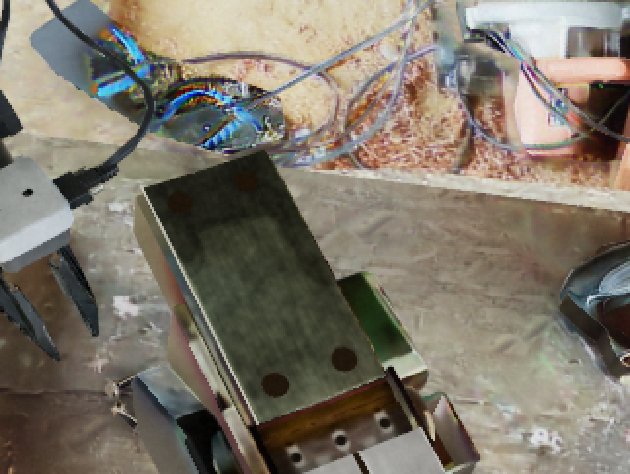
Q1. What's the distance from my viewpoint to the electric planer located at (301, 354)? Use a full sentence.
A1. The z-distance from the camera to the electric planer located at (301, 354) is 80 centimeters.

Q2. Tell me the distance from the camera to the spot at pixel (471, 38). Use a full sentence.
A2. Seen from the camera, the spot at pixel (471, 38) lies at a depth of 204 centimeters.

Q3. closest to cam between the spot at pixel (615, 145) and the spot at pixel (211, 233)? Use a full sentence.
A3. For the spot at pixel (615, 145) versus the spot at pixel (211, 233), closer to the camera is the spot at pixel (211, 233).

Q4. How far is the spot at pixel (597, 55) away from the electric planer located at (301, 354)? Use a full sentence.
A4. The straight-line distance between the spot at pixel (597, 55) and the electric planer located at (301, 354) is 134 centimeters.

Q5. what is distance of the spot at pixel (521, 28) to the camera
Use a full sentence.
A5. The spot at pixel (521, 28) sits 204 centimeters from the camera.

